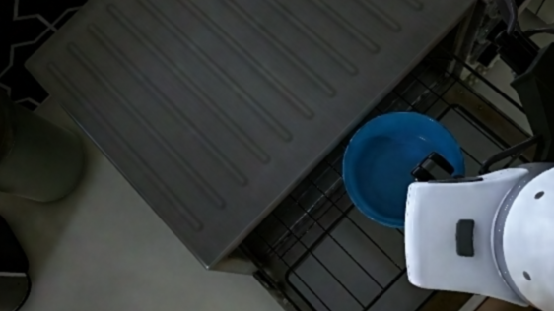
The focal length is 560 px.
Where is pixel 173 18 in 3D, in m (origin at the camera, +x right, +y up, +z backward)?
(-0.104, 0.138, -0.558)

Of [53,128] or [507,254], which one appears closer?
[507,254]

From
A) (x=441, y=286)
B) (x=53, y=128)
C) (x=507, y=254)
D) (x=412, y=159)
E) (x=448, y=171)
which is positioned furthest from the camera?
(x=53, y=128)

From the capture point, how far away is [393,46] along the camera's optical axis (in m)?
0.512

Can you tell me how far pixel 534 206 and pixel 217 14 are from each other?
0.363m

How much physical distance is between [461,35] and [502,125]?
14.2cm

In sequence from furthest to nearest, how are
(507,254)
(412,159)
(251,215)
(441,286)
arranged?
(412,159)
(251,215)
(441,286)
(507,254)

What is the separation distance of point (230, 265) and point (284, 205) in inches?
6.18

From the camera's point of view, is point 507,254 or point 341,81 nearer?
point 507,254

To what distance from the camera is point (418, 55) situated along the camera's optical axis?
50.7 cm

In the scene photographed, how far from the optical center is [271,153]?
50.8 cm

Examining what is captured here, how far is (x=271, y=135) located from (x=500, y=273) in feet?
0.815

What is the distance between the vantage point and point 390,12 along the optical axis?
52.0 cm

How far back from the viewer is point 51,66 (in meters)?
0.569

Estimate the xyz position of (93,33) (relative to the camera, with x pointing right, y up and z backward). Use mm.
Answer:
(-189, 125, -570)

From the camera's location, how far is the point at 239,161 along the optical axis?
1.678ft

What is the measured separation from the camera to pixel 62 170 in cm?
76.9

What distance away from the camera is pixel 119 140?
0.536 metres

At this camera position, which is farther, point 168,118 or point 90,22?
point 90,22

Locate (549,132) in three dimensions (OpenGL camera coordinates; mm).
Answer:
(176, 15, -361)

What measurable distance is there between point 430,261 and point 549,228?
81mm

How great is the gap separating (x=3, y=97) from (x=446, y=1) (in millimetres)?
508

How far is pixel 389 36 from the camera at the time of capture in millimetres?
515
